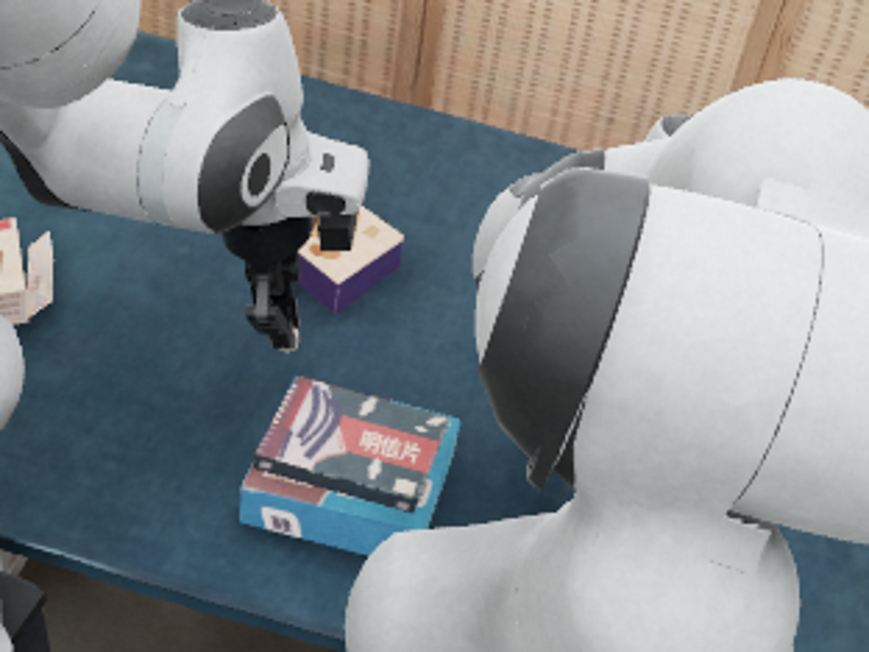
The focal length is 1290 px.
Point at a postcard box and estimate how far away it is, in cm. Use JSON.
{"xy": [343, 461], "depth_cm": 111.4}
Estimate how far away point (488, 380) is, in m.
0.460
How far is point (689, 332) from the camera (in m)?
0.429
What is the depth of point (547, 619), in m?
0.499
